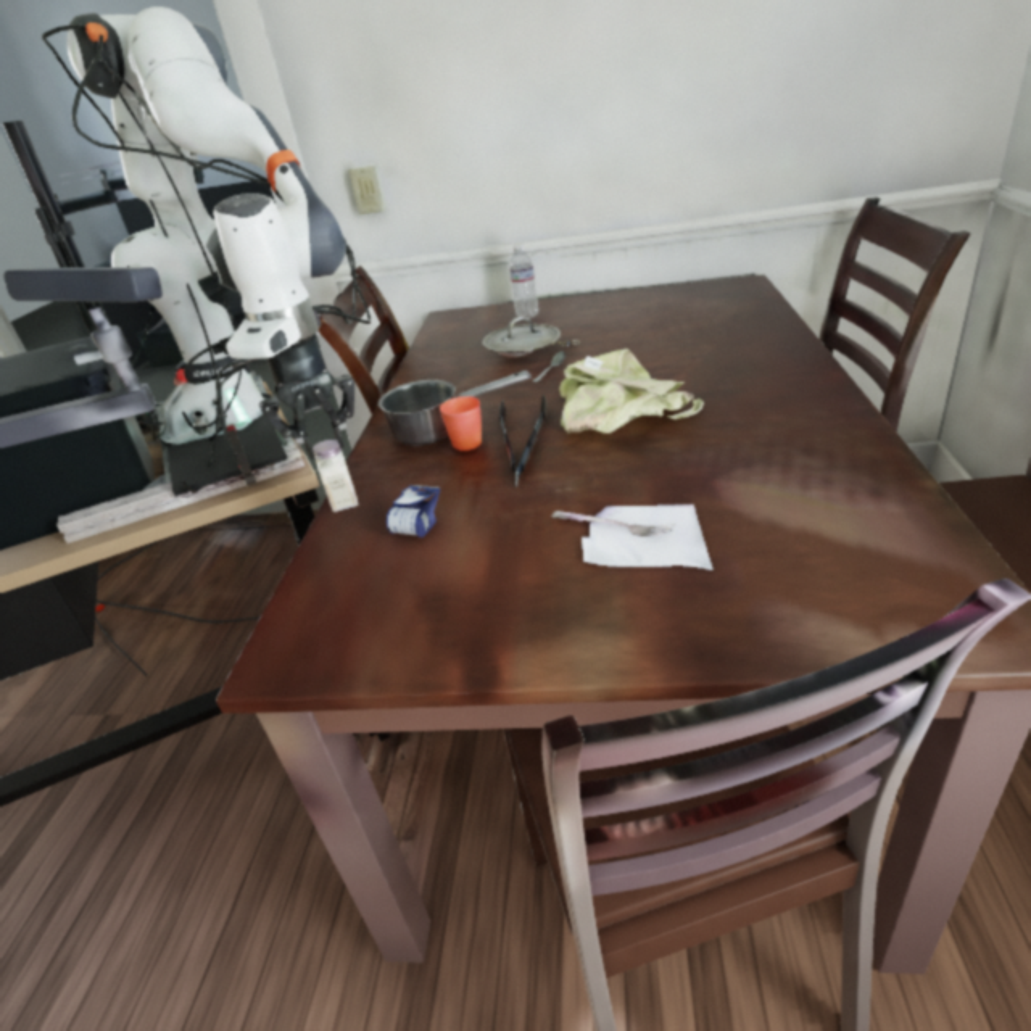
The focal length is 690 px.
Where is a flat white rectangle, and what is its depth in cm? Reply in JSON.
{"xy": [659, 546], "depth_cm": 98.3}
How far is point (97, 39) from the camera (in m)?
0.95
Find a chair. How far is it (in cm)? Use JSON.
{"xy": [720, 775], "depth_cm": 63.0}
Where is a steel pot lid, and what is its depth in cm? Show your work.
Pixel: (514, 334)
Edge pixels: (486, 335), (560, 335)
Span in pixels = 560 - 486 = 74 px
True span ≈ 19.2 cm
Depth = focal length · true span / span in pixels = 690 · 19.2 / 74 = 179.0 cm
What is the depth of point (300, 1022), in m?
1.22
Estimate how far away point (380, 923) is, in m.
1.20
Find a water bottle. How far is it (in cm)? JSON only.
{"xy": [525, 295], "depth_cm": 186.9}
